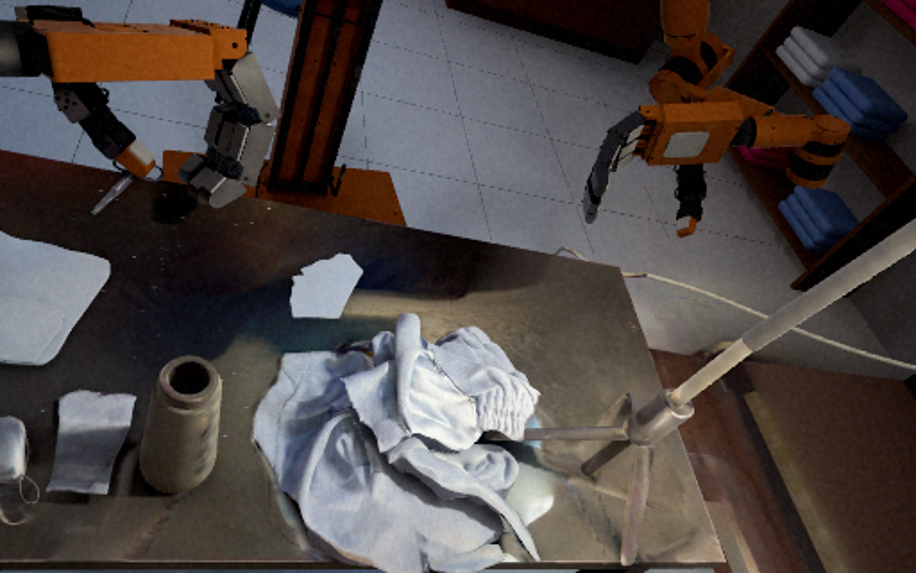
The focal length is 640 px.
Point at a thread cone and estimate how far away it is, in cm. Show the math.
Position in the image: (179, 385)
Edges: (147, 421), (217, 427)
Span in the image = sqrt((217 - 147)^2 + (427 - 421)^2) = 70 px
True span: about 4.5 cm
Depth = focal length * true span / span in the image = 640 * 4.5 / 70 = 41.1 cm
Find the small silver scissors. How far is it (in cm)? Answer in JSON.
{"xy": [129, 178], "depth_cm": 65.9}
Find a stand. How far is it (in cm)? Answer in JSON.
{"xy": [661, 412], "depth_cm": 54.1}
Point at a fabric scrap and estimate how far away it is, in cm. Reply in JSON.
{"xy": [101, 419], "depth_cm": 49.1}
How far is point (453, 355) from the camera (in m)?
0.586
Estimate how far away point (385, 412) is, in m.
0.508
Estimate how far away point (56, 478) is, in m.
0.445
